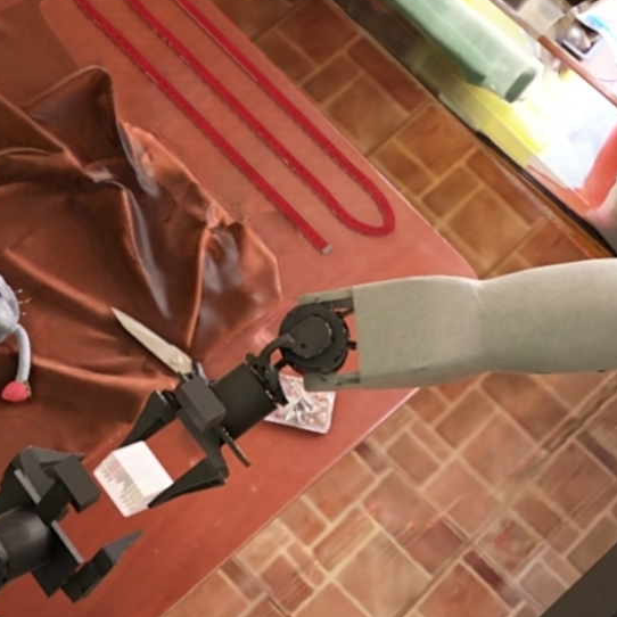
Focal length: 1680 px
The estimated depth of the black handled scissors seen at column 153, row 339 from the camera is 6 ft.
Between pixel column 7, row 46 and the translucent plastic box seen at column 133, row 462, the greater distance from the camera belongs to pixel column 7, row 46.
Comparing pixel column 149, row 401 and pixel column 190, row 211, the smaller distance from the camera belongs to pixel column 149, row 401.
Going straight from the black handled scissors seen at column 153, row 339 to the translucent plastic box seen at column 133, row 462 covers 1 ft.
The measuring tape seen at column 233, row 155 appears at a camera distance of 7 ft.
